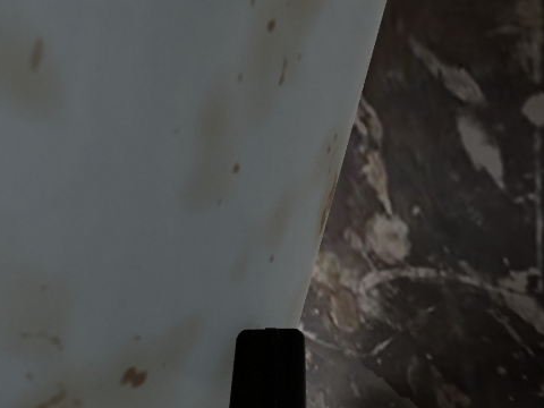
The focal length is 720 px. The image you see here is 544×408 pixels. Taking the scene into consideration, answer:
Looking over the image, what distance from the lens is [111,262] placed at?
0.319 ft

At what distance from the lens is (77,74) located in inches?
3.39

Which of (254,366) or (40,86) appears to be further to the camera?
(254,366)

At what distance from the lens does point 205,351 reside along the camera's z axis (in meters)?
0.118

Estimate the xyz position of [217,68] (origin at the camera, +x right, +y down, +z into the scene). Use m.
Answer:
(-0.007, -0.018, 0.097)

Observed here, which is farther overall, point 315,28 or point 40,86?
point 315,28

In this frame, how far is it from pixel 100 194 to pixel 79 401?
0.031 m

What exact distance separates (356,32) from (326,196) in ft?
0.104

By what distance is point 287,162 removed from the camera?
117mm

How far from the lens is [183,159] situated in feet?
0.324

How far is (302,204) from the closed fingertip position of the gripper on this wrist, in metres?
0.029

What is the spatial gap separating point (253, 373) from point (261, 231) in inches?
0.90

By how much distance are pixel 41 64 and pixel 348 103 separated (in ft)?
0.197

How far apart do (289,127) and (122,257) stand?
34 mm

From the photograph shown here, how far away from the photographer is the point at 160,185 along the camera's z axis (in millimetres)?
98

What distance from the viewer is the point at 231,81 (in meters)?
0.100

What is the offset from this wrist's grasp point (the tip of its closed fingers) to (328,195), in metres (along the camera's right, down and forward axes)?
(0.011, -0.030, 0.011)

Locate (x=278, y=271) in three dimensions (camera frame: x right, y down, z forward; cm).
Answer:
(0.1, 1.2, 12.7)

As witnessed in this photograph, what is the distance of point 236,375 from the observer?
0.359ft

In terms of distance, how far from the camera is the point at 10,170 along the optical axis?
3.43 inches

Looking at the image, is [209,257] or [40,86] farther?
[209,257]

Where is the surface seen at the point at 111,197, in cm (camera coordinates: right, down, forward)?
(-2.1, -0.1, 9.4)
